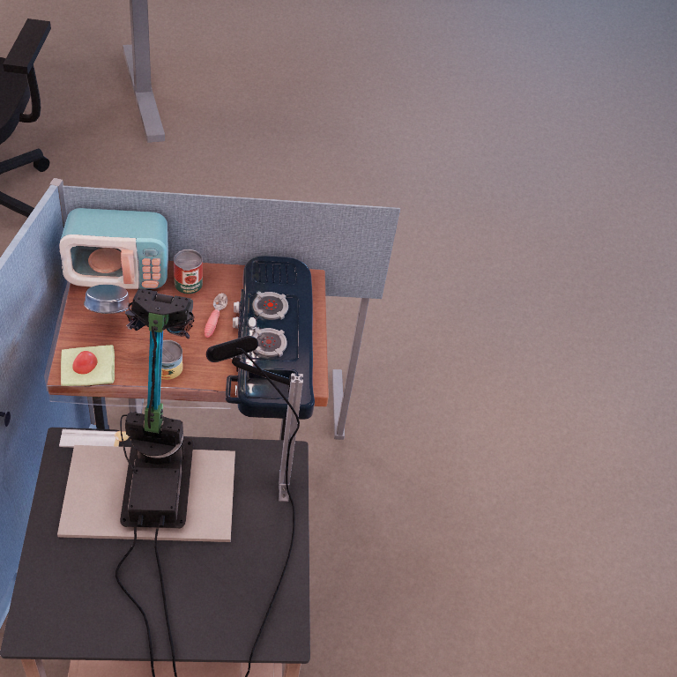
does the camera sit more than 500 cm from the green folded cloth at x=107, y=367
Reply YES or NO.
NO
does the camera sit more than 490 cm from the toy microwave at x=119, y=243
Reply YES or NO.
NO
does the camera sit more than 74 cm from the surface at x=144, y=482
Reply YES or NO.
YES
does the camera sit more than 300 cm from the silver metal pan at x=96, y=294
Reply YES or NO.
NO
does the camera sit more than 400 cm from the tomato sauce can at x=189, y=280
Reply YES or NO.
NO
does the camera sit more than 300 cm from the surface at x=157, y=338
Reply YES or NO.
NO
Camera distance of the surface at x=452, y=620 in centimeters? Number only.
251
